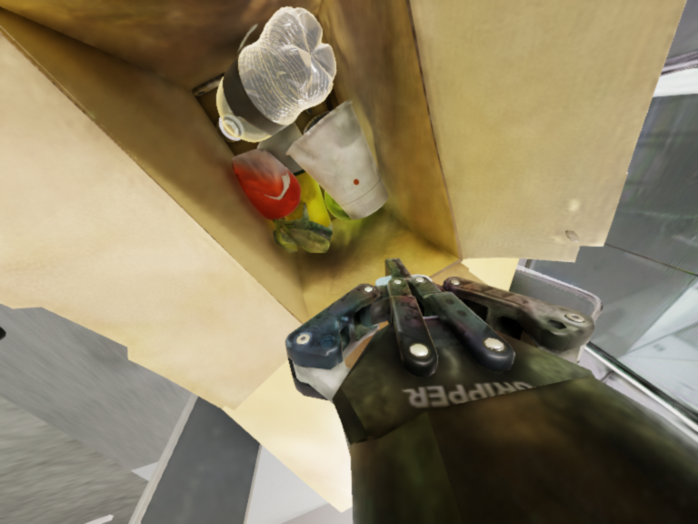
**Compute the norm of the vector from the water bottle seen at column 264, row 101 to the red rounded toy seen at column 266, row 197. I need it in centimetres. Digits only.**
8.5

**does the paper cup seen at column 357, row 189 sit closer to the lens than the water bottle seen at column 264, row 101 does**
No

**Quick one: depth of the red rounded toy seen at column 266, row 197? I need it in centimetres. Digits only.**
23.2

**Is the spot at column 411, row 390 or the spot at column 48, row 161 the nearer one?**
spot at column 411, row 390

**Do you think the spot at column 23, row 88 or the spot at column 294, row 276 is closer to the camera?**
spot at column 23, row 88

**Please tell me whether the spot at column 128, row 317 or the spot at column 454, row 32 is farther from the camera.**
spot at column 128, row 317

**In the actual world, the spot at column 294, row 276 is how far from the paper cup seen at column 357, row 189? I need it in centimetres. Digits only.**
12.7

